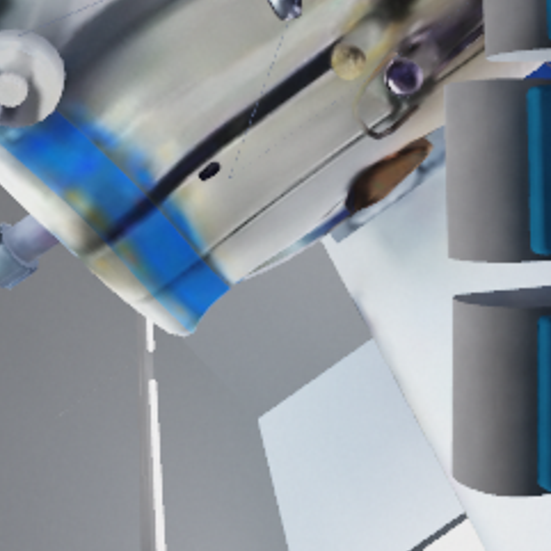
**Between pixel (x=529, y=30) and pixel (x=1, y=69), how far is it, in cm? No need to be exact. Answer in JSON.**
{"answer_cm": 8}

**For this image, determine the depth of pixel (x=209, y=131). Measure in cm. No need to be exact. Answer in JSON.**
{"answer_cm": 16}

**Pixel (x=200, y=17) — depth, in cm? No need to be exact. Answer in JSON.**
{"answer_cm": 14}

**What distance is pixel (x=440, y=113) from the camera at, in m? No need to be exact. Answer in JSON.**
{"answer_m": 0.16}

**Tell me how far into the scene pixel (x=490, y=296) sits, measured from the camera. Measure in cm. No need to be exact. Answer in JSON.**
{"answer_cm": 11}

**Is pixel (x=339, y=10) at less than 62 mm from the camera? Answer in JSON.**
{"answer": false}

